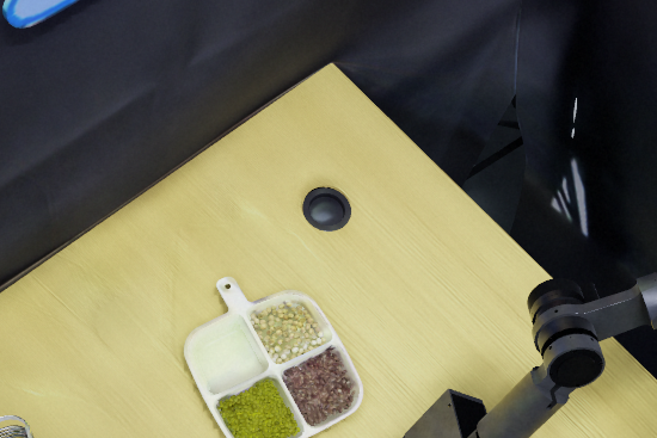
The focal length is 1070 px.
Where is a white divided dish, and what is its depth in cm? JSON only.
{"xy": [243, 362], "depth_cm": 119.3}
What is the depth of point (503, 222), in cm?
220.5
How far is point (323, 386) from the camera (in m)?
1.191
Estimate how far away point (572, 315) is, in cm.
92.2
